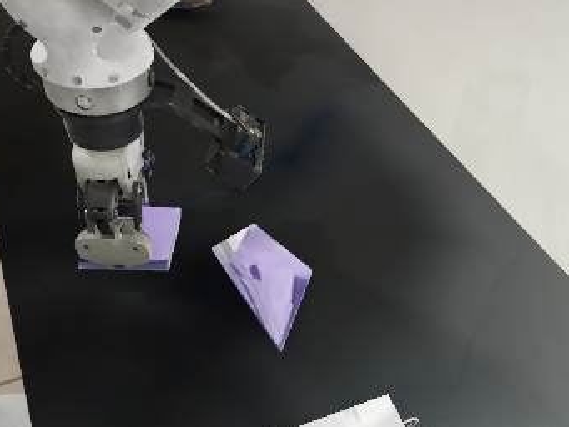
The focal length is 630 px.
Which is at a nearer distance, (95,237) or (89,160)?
(89,160)

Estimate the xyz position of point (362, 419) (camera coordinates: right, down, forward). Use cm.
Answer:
(5.5, 14.6, 43.7)

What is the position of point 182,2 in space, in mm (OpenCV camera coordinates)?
(-140, -293, 915)

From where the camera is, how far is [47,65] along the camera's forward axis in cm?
43.4

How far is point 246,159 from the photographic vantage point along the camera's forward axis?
51.0 cm

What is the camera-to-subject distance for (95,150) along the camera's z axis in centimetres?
49.2

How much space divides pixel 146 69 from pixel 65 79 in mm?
54

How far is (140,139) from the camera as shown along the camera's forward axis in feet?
1.80

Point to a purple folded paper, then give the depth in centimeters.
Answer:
(259,259), 57.6 centimeters

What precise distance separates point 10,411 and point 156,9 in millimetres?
789

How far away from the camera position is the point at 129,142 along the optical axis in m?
0.50

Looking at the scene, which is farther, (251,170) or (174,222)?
(174,222)

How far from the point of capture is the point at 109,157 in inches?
19.24

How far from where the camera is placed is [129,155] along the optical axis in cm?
51.1

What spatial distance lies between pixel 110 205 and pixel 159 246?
89mm

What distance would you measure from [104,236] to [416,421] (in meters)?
0.29

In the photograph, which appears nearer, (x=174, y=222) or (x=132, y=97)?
(x=132, y=97)

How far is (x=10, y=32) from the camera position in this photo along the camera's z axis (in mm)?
500
